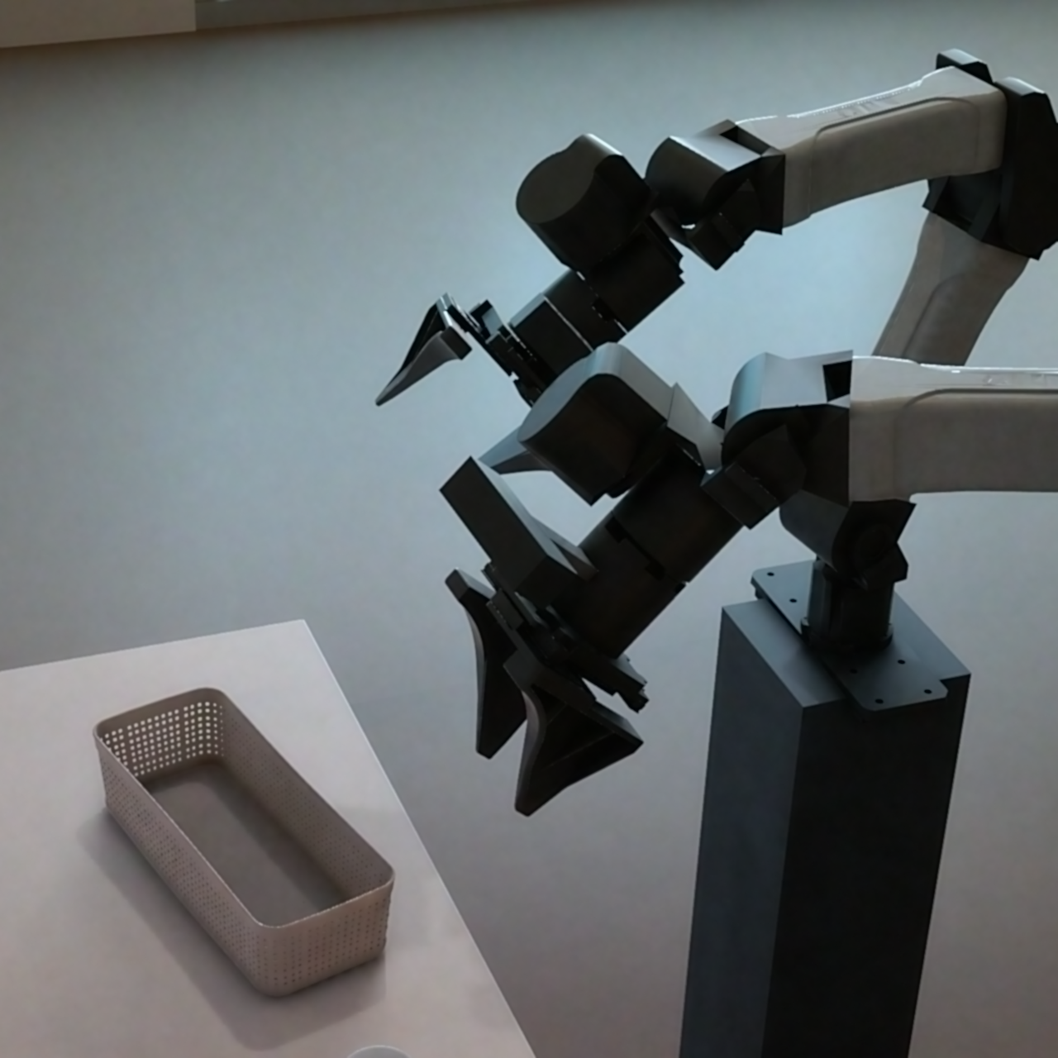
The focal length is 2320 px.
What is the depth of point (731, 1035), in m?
1.912
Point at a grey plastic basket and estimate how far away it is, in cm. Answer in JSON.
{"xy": [197, 829], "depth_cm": 152.9}
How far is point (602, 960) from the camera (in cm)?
256.4
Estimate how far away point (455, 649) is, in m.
3.078
